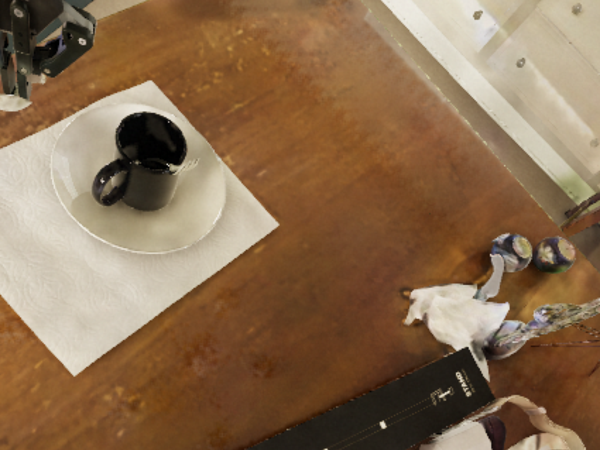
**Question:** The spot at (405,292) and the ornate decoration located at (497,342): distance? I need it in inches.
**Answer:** 6.3 inches.

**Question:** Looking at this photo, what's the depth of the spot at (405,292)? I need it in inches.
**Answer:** 31.4 inches.

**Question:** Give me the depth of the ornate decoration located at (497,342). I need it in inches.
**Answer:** 30.6 inches.

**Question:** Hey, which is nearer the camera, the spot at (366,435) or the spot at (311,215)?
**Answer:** The spot at (366,435).

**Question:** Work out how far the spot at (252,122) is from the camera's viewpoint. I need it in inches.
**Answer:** 32.9 inches.

